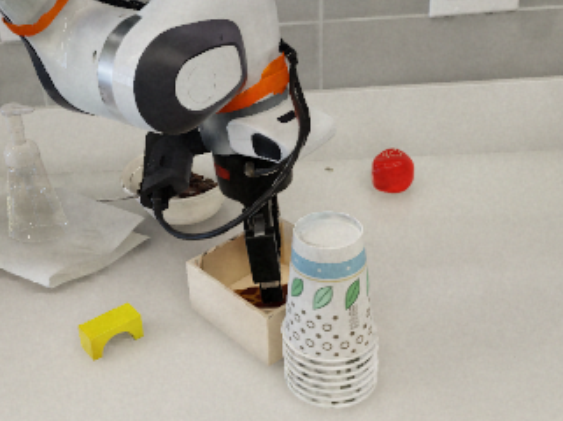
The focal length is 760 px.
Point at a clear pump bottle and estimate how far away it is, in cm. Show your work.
Pixel: (28, 207)
Opposite edges: (7, 207), (57, 196)
Size in the image = √((57 - 7)² + (207 - 196)²) = 51 px
Real size ≈ 6.5 cm
Distance from the camera = focal length · real size / size in the image = 760 · 6.5 / 51 = 96.9 cm
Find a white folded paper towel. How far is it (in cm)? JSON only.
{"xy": [102, 241], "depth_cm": 97.5}
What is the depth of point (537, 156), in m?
1.083
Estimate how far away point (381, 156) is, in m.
1.024
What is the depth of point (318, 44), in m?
1.050
